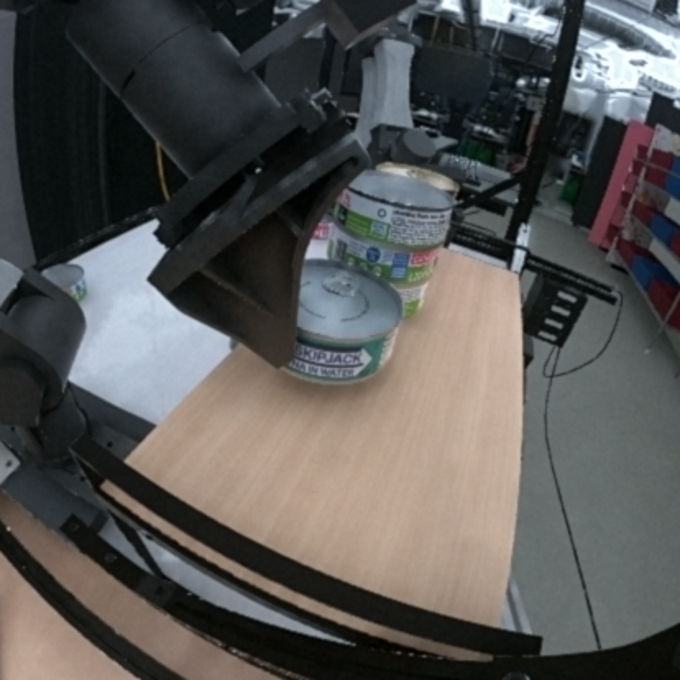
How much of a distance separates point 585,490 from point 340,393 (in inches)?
62.83

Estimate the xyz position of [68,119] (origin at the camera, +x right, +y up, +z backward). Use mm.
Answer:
(-1089, 864, -1107)

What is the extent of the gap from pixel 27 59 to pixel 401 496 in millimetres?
1536

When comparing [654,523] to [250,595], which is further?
[654,523]

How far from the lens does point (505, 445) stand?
0.701ft

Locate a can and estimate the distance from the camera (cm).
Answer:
(322, 355), 19.9 cm

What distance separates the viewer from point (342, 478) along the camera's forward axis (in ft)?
0.604

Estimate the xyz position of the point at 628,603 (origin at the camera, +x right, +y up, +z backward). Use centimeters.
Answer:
(102.5, -96.3, -89.9)

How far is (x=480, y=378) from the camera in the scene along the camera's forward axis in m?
0.260

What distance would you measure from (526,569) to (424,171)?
1.268 metres

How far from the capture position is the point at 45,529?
24.2cm

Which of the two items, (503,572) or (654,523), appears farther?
(654,523)

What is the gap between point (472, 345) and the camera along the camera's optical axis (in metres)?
0.290

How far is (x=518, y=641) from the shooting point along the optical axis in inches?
3.80

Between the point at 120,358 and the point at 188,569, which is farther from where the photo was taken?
the point at 120,358

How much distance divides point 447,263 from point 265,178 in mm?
247

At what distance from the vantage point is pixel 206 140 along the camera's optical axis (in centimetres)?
14.2

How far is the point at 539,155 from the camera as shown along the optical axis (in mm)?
676
